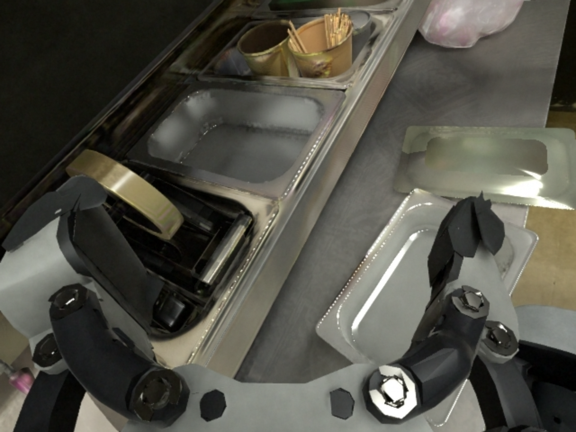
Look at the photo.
<question>What's the distance between the wooden stirrers at x=332, y=31 and the spot at pixel x=341, y=189 in inches? Just the number.</question>
<answer>10.9</answer>
<question>How far away does the wooden stirrers at x=332, y=31 sit from the point where this was shot in inches? Just the number.</question>
<answer>15.3</answer>
<question>What's the length of the vector from the rectangular grey pan at x=247, y=139 to the spot at pixel x=512, y=315 in inches? Just the number.</question>
<answer>17.0</answer>
